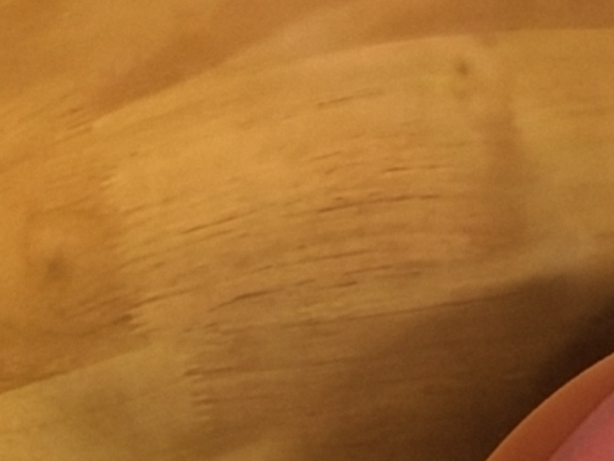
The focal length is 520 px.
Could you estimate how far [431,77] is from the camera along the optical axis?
16.3cm

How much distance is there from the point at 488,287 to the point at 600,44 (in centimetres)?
10.3

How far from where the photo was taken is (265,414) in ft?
0.484

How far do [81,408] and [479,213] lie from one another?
13.9 cm

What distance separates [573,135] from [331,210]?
0.085 metres

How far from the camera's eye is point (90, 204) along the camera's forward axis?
0.161 meters

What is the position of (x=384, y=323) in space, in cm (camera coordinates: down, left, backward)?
(2.7, -2.3, -15.1)

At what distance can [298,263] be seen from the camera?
0.155 m

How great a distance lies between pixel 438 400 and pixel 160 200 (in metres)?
0.105

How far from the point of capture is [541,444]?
0.214ft

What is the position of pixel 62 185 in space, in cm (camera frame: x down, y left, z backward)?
(-1.8, 8.1, -16.2)

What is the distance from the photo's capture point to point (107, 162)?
16.3 centimetres

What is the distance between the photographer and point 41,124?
167 millimetres

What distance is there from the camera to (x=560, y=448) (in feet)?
0.191

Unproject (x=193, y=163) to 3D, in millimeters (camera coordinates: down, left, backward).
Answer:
(-21, 35, -161)

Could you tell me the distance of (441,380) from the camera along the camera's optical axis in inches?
5.79
